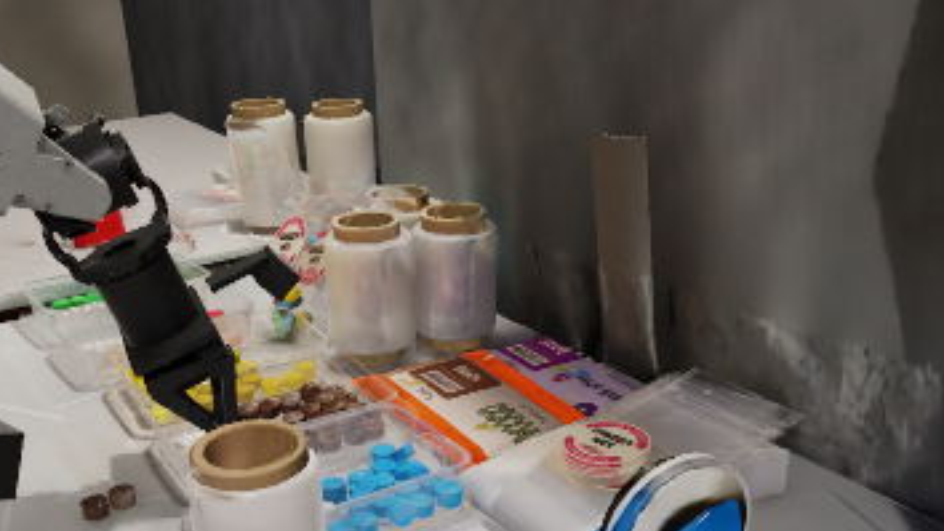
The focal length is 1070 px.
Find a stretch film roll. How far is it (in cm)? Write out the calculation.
Pixel: (462, 230)
Edges: (453, 203), (453, 352)
Apparent span = 352 − 203 = 149 px
Actual span ≈ 13.7 cm
Distance = focal length × actual span / apparent span = 1070 × 13.7 / 149 = 98.4 cm
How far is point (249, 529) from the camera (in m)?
0.530
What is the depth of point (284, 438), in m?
0.567
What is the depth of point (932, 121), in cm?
63.8
